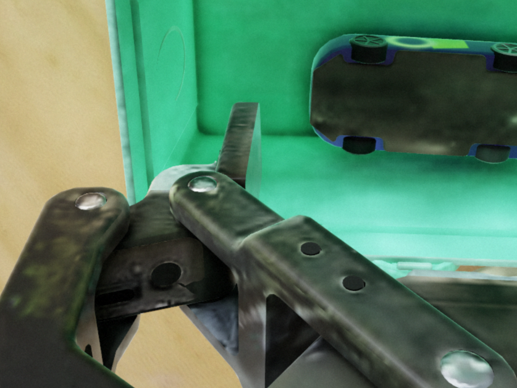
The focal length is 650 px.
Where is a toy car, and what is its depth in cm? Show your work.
Pixel: (355, 105)
Opposite edges: (431, 154), (438, 39)
Apparent size = √((438 - 431)² + (154 - 39)²) = 115 px
True size ≈ 3.3 cm
Distance from the camera = focal length × true size / apparent size = 650 × 3.3 / 115 = 18.7 cm
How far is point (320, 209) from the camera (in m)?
0.176
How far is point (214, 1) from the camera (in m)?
0.194
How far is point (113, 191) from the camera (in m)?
0.113
